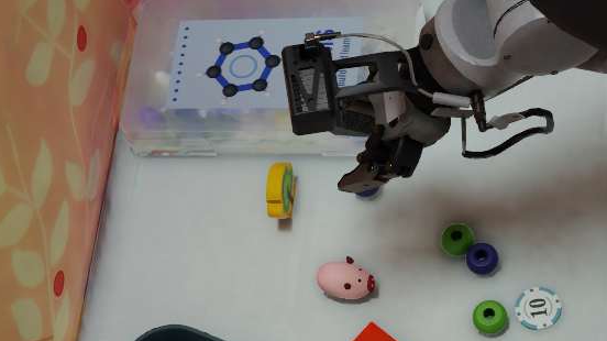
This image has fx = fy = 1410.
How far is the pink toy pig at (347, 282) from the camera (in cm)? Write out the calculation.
Actual span ≈ 4.7 cm
Opposite edges: (325, 264), (363, 296)
Apparent span = √((363 - 325)² + (296 - 264)²) = 50 px
Depth = focal length × actual span / apparent span = 1410 × 4.7 / 50 = 132.5 cm
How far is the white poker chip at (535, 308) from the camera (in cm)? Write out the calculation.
Actual span ≈ 4.2 cm
Opposite edges: (514, 308), (561, 308)
Apparent span = 561 - 514 = 47 px
Depth = focal length × actual span / apparent span = 1410 × 4.2 / 47 = 126.0 cm
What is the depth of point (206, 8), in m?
1.421
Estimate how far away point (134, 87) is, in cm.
140.5
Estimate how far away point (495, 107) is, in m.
1.361
